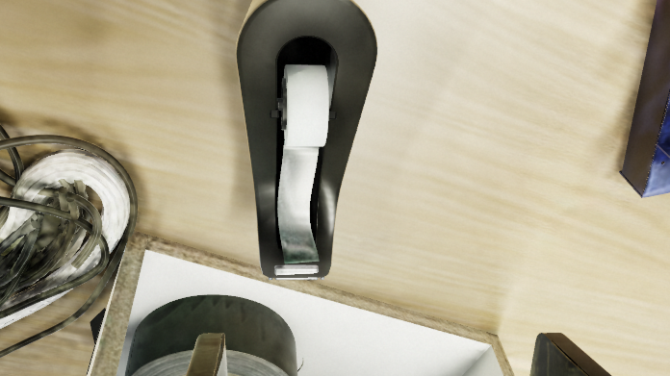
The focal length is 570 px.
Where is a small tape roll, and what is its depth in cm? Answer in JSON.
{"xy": [312, 110], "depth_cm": 26.9}
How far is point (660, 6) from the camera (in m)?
0.307
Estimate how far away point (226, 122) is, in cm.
34.0
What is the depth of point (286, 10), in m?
0.235
